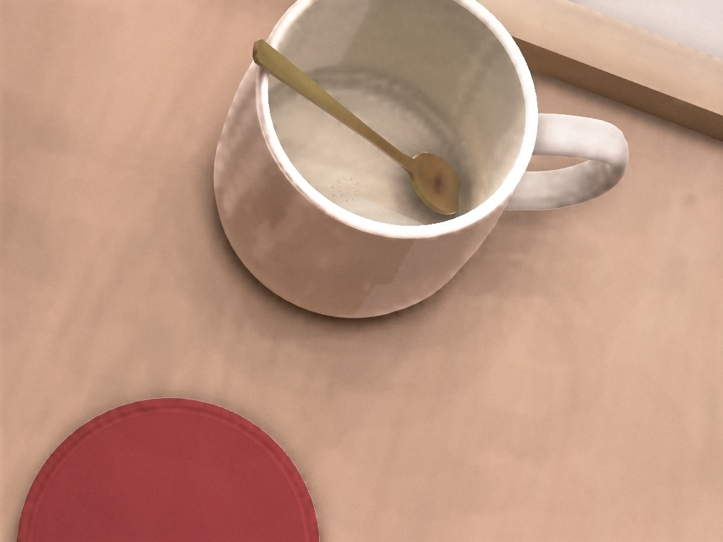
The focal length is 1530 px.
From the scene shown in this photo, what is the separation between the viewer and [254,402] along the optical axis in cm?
47.1

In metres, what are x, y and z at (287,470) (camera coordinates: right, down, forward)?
(-0.022, 0.060, 0.464)

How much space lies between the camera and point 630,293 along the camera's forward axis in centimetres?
50.9

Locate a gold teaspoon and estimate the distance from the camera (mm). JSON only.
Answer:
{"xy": [442, 185], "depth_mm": 493}

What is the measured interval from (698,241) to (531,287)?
64 millimetres

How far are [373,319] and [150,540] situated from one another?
0.099 metres

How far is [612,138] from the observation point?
447 mm

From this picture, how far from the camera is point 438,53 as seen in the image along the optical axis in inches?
18.54

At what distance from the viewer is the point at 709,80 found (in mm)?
521

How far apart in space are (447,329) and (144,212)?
10.4cm

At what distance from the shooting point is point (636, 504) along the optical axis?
1.599 feet

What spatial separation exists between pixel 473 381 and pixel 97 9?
0.172m

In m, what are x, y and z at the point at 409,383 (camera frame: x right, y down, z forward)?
(0.015, 0.036, 0.484)

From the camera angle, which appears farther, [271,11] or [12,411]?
[271,11]

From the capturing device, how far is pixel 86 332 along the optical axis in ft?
1.531

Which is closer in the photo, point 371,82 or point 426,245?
point 426,245

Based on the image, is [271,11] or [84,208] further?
[271,11]

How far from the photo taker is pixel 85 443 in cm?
45.4
